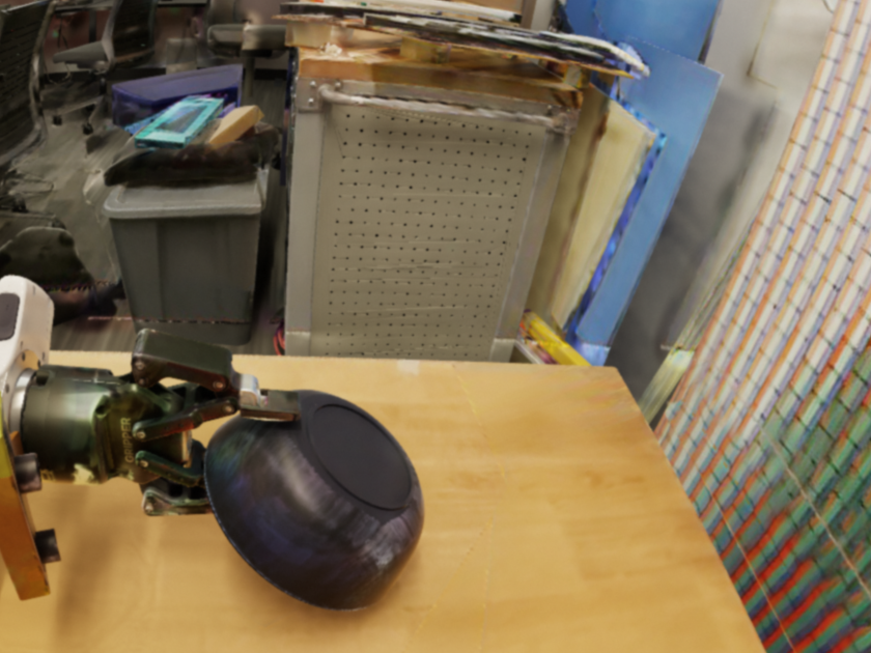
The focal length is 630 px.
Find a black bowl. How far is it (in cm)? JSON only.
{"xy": [347, 500], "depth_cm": 36.9}
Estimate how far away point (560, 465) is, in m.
0.58
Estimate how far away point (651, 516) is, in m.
0.55
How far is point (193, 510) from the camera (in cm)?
39.8
